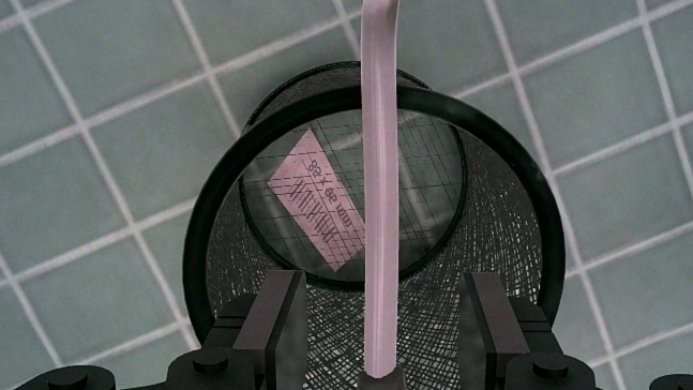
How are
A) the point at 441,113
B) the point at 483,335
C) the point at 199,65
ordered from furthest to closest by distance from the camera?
1. the point at 199,65
2. the point at 441,113
3. the point at 483,335

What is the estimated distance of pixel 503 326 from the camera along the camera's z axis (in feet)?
0.42

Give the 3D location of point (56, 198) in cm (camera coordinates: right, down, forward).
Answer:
(-10.0, 0.1, 27.5)

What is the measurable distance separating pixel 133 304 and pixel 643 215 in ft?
0.61

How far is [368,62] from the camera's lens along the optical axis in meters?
0.17

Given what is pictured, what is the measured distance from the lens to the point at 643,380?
12.02 inches

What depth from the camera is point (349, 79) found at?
8.80 inches

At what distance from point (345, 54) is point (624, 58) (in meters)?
0.10

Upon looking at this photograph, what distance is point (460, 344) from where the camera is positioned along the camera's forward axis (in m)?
0.15

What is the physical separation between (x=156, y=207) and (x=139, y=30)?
0.197ft

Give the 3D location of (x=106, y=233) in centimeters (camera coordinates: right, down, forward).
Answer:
(-8.4, 1.3, 27.9)

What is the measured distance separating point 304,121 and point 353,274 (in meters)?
0.12

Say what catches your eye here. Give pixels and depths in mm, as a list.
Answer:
- black mesh pen holder (320, 223): 281 mm

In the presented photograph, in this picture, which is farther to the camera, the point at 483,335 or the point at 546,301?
the point at 546,301

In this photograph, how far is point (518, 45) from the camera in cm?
26.9

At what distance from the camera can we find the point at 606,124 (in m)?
0.28

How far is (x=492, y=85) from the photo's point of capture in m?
0.27

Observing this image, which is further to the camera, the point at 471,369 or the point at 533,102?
the point at 533,102
